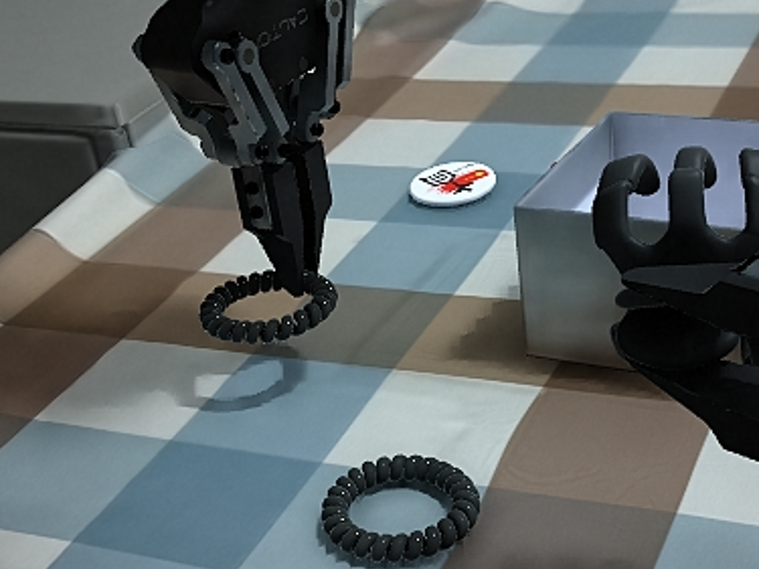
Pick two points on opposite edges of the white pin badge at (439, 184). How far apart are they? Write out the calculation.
Actual size ≈ 4.3 cm
Endpoints: (410, 184), (493, 184)
Size in pixels = 493 - 410 = 83 px
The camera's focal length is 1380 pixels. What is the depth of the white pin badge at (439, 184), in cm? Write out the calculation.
Depth = focal length · actual size / size in pixels = 1380 · 4.3 / 83 = 71.5 cm
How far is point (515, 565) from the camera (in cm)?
43.6
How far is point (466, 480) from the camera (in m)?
0.465
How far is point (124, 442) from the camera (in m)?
0.527
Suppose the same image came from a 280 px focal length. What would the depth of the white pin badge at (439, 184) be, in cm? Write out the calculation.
Depth = focal length · actual size / size in pixels = 280 · 4.3 / 83 = 14.5 cm
